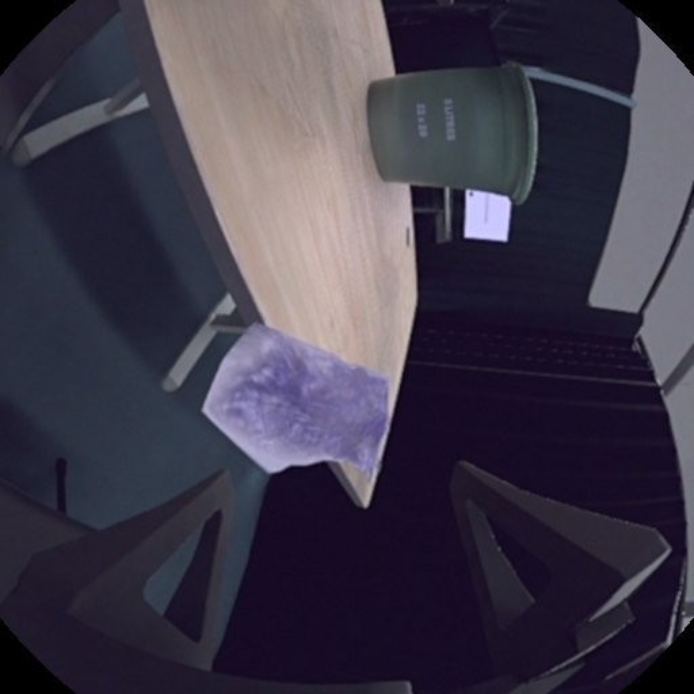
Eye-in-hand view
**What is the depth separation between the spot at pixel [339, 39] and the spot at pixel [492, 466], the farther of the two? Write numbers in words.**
one thousand fifteen millimetres

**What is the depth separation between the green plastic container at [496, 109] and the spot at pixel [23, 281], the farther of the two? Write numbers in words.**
one hundred twelve millimetres

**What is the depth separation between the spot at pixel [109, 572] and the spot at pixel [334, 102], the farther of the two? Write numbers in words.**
one hundred eighty millimetres

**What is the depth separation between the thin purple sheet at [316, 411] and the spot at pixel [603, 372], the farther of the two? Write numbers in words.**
one thousand one hundred thirty-three millimetres

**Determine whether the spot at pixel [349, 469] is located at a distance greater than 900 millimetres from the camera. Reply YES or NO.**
NO

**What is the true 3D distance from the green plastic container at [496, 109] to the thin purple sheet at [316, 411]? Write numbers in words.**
three hundred sixty-four millimetres

